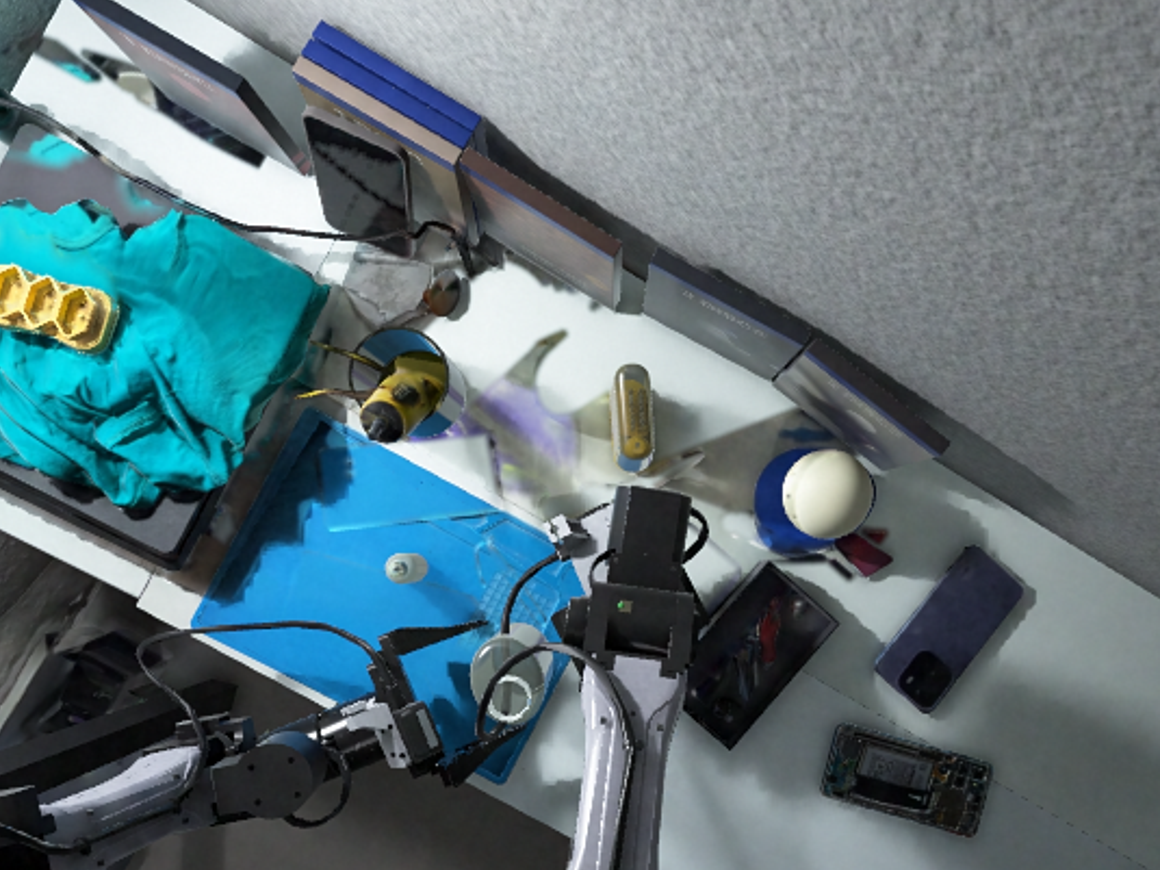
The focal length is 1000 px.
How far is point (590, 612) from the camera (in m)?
0.630
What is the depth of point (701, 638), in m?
0.910
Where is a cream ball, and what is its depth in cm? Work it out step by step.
Position in the image: (833, 484)
Edge pixels: (783, 493), (873, 493)
Span in pixels = 873 - 783 = 90 px
Real span: about 7.9 cm
Depth = focal length * real span / span in pixels = 1000 * 7.9 / 90 = 87.8 cm
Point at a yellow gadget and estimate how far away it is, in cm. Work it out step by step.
Position in the image: (92, 328)
Edge pixels: (42, 336), (58, 282)
Span in pixels = sqrt((58 - 42)^2 + (336 - 282)^2) = 56 px
Real span: about 4.2 cm
Depth = focal length * real span / span in pixels = 1000 * 4.2 / 56 = 75.0 cm
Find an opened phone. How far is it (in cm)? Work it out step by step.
Position in the image: (950, 792)
Edge pixels: (828, 757), (986, 802)
Span in pixels = sqrt((986 - 828)^2 + (802 - 757)^2) = 164 px
Real span: about 16.1 cm
Depth = focal length * real span / span in pixels = 1000 * 16.1 / 164 = 98.2 cm
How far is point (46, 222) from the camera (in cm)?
77.7
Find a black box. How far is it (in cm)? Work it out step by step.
Position in the image: (718, 669)
Edge pixels: (692, 717), (802, 590)
Span in pixels = sqrt((802 - 692)^2 + (717 - 590)^2) = 168 px
Real span: about 15.9 cm
Depth = focal length * real span / span in pixels = 1000 * 15.9 / 168 = 94.6 cm
